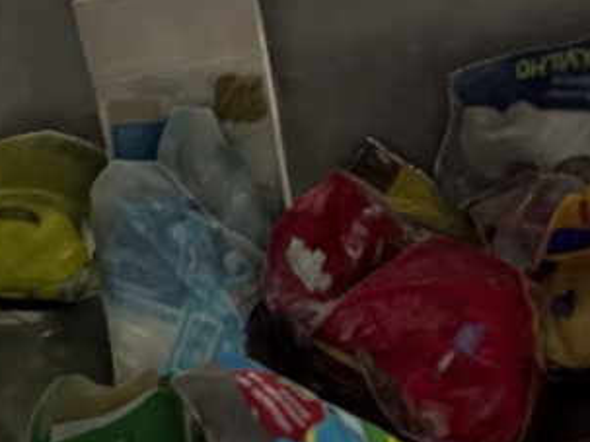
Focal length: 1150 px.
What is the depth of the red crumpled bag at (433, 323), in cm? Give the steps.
Physical size: about 12.2 cm
Opposite edges: (380, 269), (529, 421)
Apparent size = sqrt((529 - 380)^2 + (421 - 269)^2) = 213 px
Distance from the camera = focal length * physical size / apparent size = 1150 * 12.2 / 213 = 65.9 cm
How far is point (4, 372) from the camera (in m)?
0.674
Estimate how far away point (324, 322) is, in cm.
66.1
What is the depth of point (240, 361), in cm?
45.1
